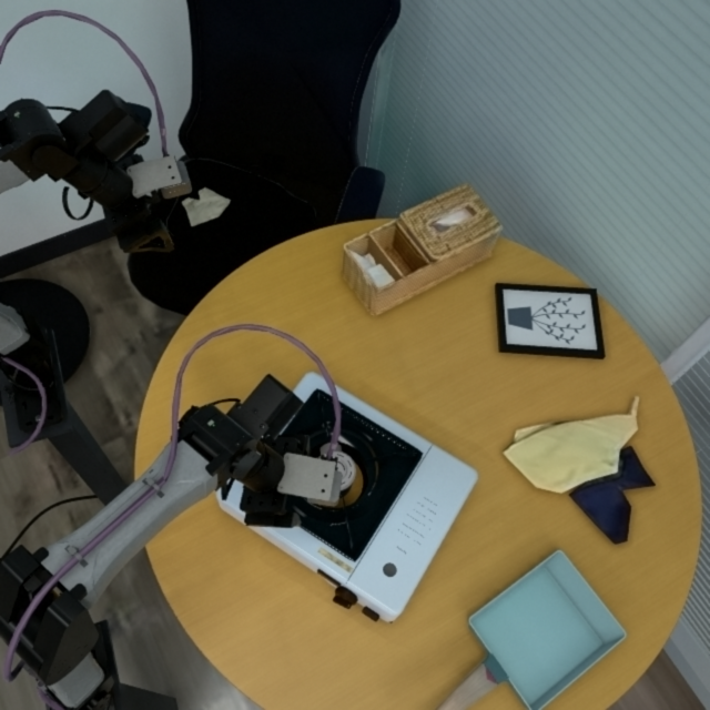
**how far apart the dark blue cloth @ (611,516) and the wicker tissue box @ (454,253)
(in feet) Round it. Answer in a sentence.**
The distance from the dark blue cloth @ (611,516) to the wicker tissue box @ (454,253) is 2 ft.

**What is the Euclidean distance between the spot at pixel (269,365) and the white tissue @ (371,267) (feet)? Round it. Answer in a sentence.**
Between the spot at pixel (269,365) and the white tissue @ (371,267), the distance is 1 ft.

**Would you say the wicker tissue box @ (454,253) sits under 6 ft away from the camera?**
Yes

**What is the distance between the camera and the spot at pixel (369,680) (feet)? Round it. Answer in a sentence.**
Judging by eye, the spot at pixel (369,680) is 3 ft from the camera.

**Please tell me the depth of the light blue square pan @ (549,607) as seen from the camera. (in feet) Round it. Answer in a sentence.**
The light blue square pan @ (549,607) sits 4 ft from the camera.

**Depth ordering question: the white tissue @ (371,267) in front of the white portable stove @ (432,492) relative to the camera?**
No

